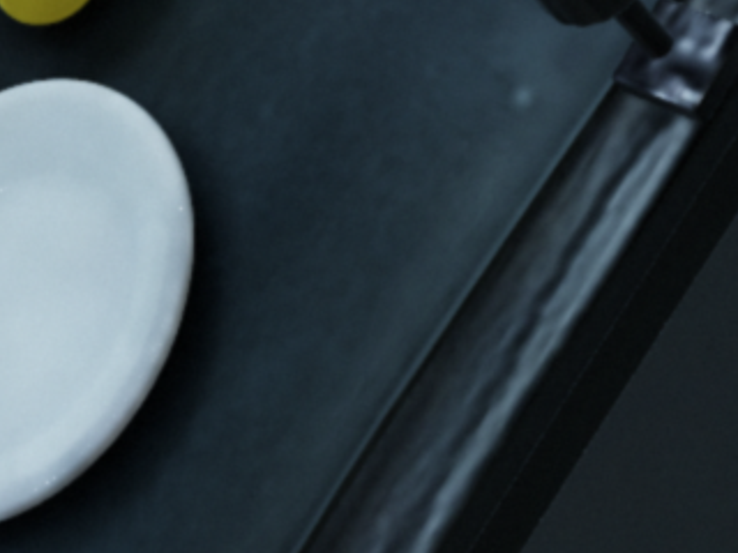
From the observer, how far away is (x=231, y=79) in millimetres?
432

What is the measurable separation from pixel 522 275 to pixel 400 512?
4.9 centimetres

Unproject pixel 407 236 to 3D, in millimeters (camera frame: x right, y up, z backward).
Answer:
(7, 8, -392)

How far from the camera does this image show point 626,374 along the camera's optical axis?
1.258 feet

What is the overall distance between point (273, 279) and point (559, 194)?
0.062 meters

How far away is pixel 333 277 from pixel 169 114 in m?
0.064

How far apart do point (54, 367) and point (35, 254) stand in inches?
1.14

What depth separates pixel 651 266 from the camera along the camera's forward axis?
1.228 feet

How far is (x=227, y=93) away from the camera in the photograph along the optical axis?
43.1 cm

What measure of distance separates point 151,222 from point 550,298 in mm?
90

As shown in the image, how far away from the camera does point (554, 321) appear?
0.369 meters

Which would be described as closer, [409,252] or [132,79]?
[409,252]

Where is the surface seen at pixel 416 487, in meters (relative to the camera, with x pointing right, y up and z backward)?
(0.009, -0.038, -0.371)

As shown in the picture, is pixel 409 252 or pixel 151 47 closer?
pixel 409 252

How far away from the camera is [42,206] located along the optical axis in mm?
442

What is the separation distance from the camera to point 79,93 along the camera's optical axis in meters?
0.436

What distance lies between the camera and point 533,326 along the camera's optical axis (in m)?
0.371

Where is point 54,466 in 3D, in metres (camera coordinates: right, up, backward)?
(-0.061, -0.037, -0.400)

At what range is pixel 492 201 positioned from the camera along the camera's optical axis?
385 millimetres
